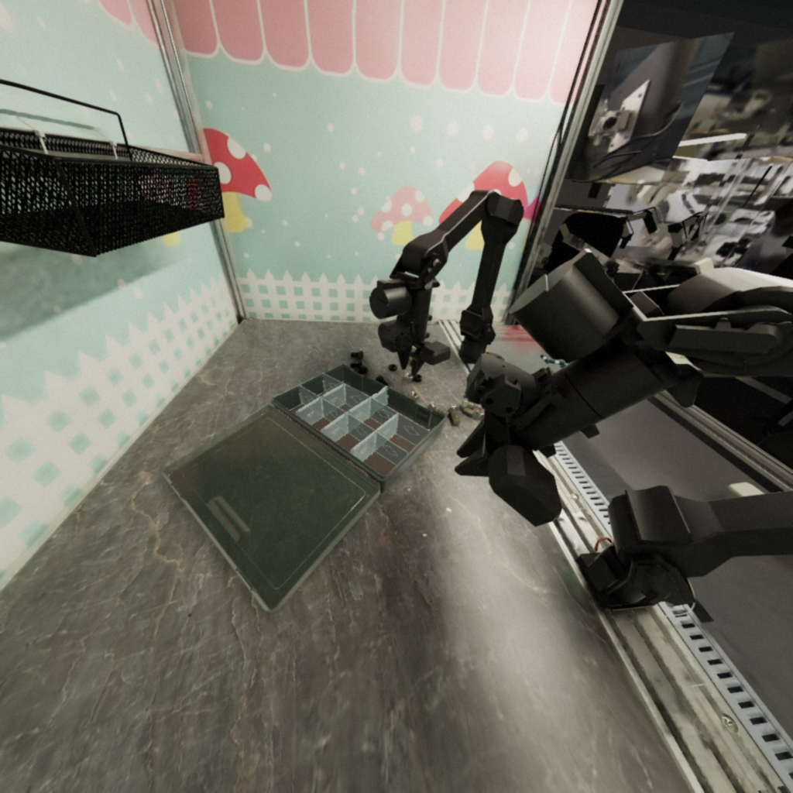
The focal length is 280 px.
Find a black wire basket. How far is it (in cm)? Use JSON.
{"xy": [56, 225], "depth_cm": 34.4}
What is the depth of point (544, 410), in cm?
25.1
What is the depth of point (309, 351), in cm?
82.4
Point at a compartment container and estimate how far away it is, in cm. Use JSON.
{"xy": [356, 425], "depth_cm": 52.7}
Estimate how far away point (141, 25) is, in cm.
57.8
